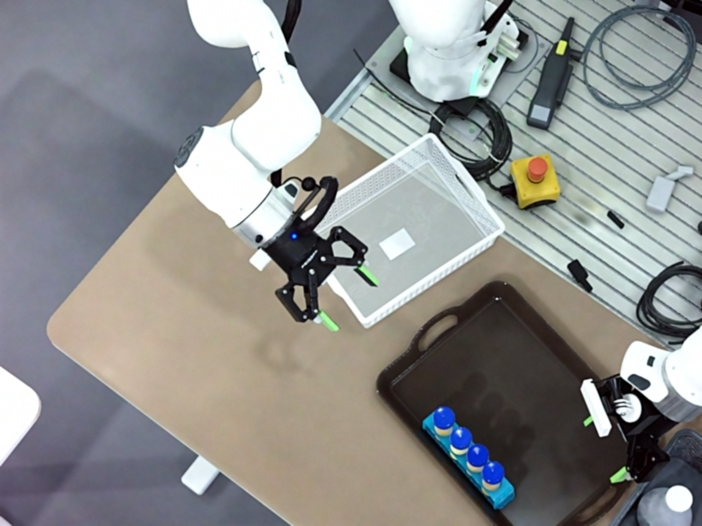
I'd like to know the distance between the blue test tube rack at (504,493) and the white plastic basket at (422,215).
0.51m
How far does the camera sit from the surface at (261,4)?
2.20m
Estimate how far the emergency stop button at (538,181) lies from the surface at (275,351) in the physical scene.
0.57m
please estimate depth for the white plastic basket at (422,215)
2.52m
Estimate how far the surface at (534,417) lies from the surface at (261,4) in the physical scene.
0.79m
Camera-to-blue test tube rack at (504,493) range?
2.29m
